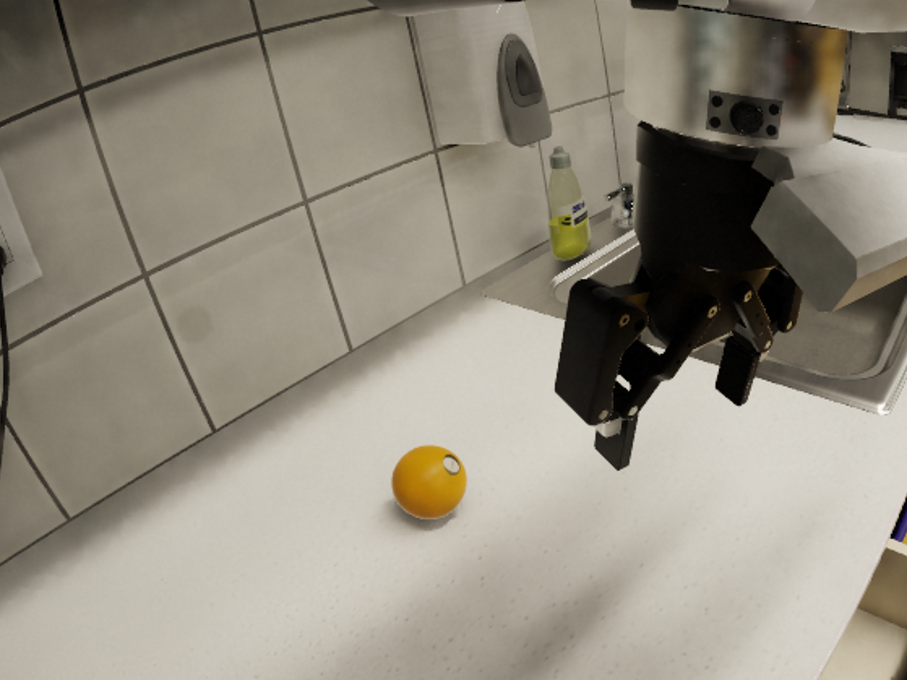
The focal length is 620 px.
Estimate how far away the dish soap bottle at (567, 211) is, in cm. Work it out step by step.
True span ≈ 13.1 cm
Opposite edges: (565, 168), (571, 259)
Apparent span = √((571 - 565)² + (259 - 168)²) = 91 px
Distance = focal length × true span / apparent span = 620 × 13.1 / 91 = 89.3 cm
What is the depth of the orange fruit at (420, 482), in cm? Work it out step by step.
True span ≈ 6.1 cm
Opposite edges: (391, 482), (467, 482)
Apparent span = 467 - 391 = 76 px
Distance = focal length × true span / apparent span = 620 × 6.1 / 76 = 49.8 cm
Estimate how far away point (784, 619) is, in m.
0.34
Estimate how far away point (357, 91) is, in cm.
67.8
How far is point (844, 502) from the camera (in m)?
0.41
